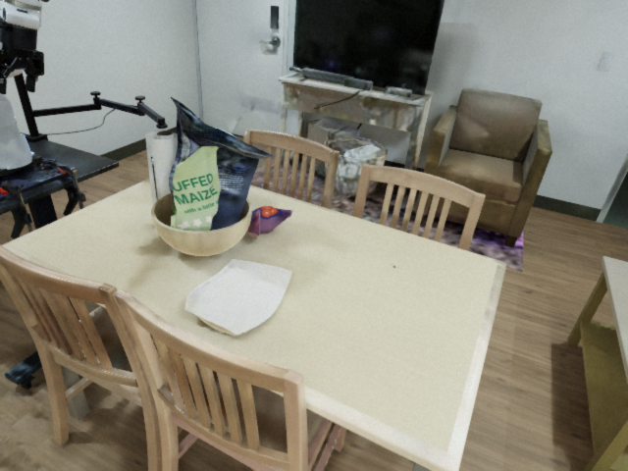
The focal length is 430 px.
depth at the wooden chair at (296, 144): 74.0 inches
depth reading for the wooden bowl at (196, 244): 45.2 inches
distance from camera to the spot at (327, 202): 73.0 inches
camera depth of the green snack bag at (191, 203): 44.2 inches
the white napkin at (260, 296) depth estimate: 43.2 inches
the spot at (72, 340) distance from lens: 45.3 inches
